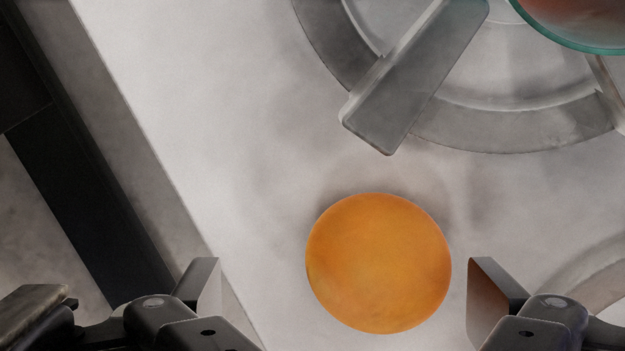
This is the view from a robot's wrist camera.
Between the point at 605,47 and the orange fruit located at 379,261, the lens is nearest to the point at 605,47.
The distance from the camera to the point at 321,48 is 18.9 cm.
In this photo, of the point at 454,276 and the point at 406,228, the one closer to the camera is the point at 406,228.
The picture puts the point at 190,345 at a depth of 10.5 cm.
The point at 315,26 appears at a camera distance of 18.7 cm.
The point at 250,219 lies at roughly 22.0 cm from the camera.
